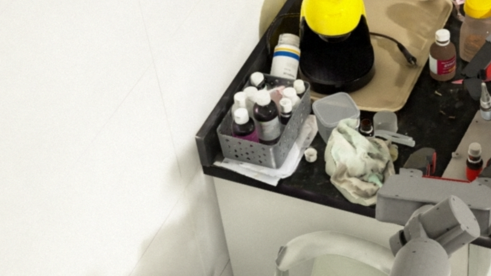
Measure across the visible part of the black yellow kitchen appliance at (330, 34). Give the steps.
True size ≈ 15.1 cm
Endpoints: (299, 38), (368, 30)
Size in the image = √((368 - 299)² + (38 - 30)²) = 69 px
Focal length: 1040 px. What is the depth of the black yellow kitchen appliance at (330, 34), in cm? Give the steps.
Distance = focal length × true size / size in the image = 1040 × 15.1 / 69 = 227.6 cm
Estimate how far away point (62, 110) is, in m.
1.638
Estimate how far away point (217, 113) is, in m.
2.134
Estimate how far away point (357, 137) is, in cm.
203.0
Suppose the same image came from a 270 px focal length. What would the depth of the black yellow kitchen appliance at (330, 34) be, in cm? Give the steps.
Distance = focal length × true size / size in the image = 270 × 15.1 / 69 = 59.1 cm
